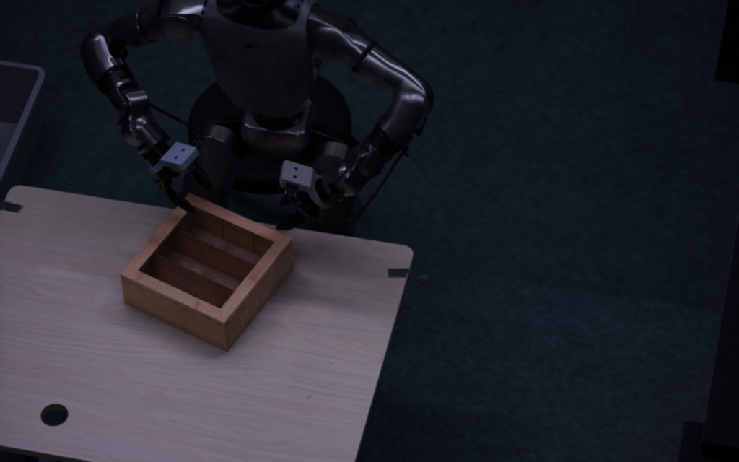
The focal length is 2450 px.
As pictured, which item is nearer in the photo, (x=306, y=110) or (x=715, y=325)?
(x=306, y=110)

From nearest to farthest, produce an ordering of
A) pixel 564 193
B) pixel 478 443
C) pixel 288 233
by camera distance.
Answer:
pixel 288 233 → pixel 478 443 → pixel 564 193

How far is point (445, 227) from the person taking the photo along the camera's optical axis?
5.465 meters

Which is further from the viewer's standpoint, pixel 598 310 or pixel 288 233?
pixel 598 310

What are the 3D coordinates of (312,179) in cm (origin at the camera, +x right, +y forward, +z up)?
(-10.4, 442.7, 9.3)

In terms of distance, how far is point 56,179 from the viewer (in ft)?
18.320

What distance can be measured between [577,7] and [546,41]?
0.139 metres

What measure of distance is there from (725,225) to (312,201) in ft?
4.436

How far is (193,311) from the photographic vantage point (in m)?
4.426

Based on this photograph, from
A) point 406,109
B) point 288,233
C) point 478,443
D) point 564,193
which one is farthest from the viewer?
point 564,193

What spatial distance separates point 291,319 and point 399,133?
41.9 centimetres

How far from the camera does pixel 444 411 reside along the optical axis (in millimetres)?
5133

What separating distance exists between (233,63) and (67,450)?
0.756m

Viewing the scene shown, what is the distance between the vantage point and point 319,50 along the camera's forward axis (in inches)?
171.72

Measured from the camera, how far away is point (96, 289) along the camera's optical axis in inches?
179.72

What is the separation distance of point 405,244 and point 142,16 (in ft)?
3.891

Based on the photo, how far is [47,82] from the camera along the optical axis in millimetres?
5785

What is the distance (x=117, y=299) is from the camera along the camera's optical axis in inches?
179.05

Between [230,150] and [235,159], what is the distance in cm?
2.4

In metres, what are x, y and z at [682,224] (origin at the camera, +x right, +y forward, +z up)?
(0.697, 5.455, 0.015)

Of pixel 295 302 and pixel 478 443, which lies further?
pixel 478 443

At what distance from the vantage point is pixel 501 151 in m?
5.608

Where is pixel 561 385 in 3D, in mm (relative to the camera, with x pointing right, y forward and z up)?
(406, 5170, -327)
